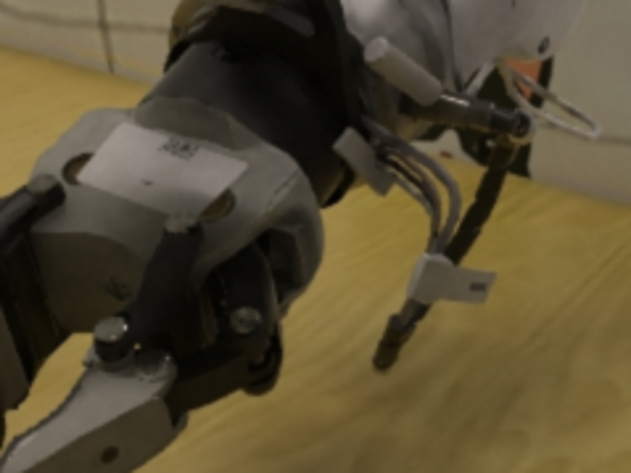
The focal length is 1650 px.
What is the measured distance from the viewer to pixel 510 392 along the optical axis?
61.0cm

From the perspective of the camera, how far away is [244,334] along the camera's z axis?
1.286 feet

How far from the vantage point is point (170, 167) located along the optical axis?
42.9 centimetres

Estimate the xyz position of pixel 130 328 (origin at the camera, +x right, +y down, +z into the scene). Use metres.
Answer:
(-0.043, 0.022, 0.387)

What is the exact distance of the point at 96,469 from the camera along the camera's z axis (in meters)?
0.38

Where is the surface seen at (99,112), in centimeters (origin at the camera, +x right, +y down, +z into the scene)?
(-5.9, -3.4, 45.1)

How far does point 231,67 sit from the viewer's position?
17.38 inches

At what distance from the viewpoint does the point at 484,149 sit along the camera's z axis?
2.730ft

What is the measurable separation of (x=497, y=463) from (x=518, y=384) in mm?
62

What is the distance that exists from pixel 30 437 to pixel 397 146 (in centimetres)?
13.6

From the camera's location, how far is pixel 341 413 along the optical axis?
584mm

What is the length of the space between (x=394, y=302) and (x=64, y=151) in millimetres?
260

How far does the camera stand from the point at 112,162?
43.4 cm

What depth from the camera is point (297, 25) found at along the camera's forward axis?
437 mm

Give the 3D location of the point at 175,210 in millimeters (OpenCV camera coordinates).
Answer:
(-35, -7, 416)
